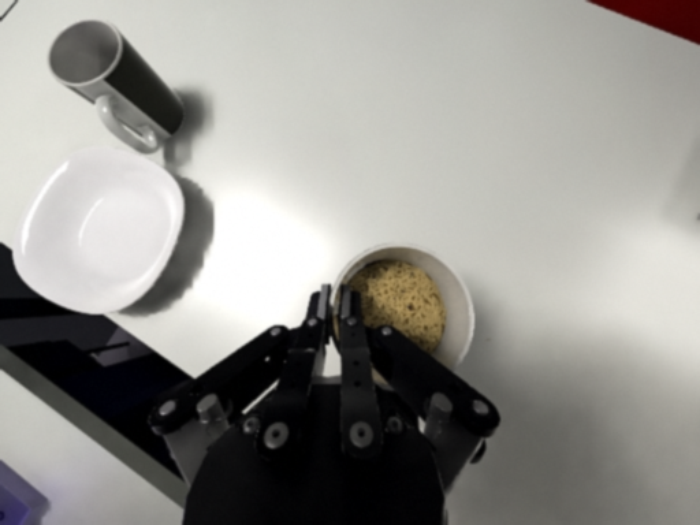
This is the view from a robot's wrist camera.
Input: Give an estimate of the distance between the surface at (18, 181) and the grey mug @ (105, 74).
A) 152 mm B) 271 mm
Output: B) 271 mm
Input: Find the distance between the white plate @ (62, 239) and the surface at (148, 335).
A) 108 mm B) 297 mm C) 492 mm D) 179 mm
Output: D) 179 mm
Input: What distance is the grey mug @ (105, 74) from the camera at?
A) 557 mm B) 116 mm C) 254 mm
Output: C) 254 mm
